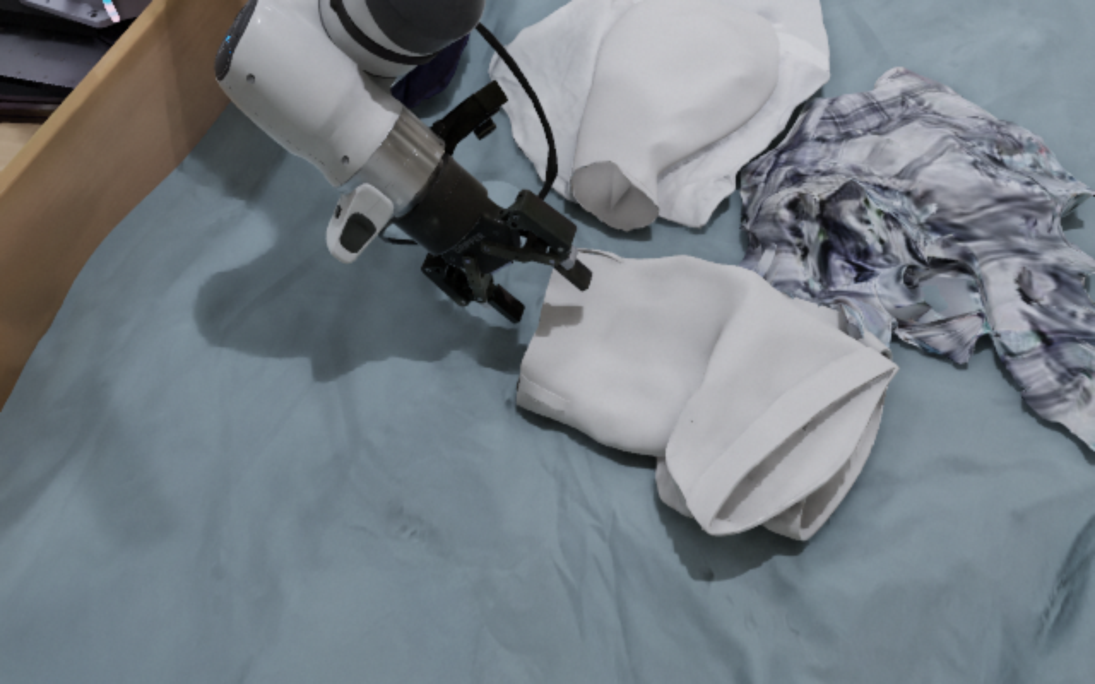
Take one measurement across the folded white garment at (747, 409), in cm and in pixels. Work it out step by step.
Physical size ≈ 31.0 cm
Edge pixels: (540, 313), (863, 464)
Size in the image = sqrt((863 - 540)^2 + (464 - 313)^2) = 357 px
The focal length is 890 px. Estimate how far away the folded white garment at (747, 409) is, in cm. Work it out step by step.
Depth = focal length * physical size / size in the image = 890 * 31.0 / 357 = 77.3 cm
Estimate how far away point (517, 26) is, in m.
1.136
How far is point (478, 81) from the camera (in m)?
1.095
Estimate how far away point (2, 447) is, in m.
0.767
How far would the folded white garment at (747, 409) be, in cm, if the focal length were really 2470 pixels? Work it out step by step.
Depth = focal length * physical size / size in the image = 2470 * 31.0 / 357 = 214.5 cm
